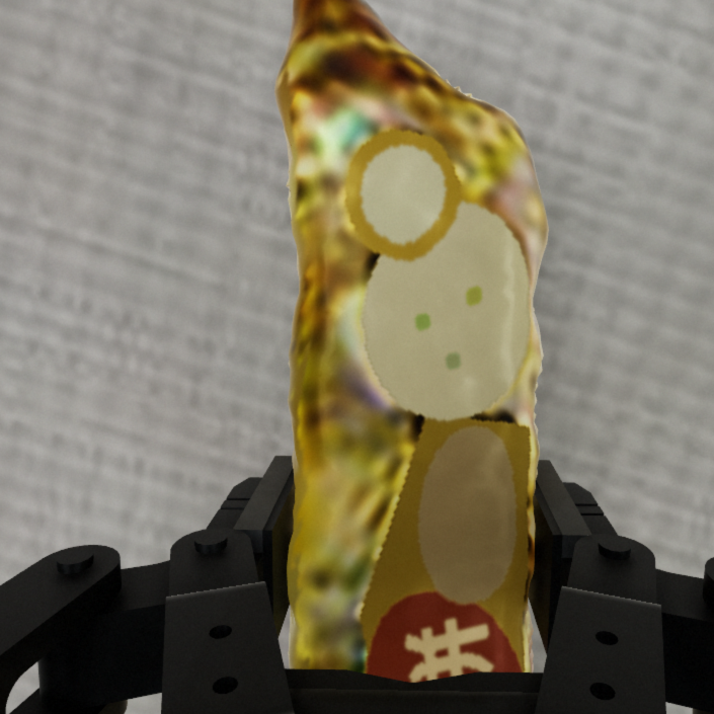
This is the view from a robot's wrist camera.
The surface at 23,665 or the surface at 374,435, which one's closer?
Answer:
the surface at 23,665
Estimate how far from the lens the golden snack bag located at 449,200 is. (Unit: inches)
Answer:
4.3 inches
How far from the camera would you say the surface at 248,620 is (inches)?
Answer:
3.3 inches
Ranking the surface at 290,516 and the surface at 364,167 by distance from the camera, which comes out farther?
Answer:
the surface at 290,516
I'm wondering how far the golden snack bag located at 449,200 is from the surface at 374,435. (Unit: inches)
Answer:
1.7 inches
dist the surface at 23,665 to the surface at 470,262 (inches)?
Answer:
3.3 inches
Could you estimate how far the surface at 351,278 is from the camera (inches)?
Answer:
4.6 inches
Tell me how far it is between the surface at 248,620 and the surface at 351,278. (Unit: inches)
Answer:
2.2 inches
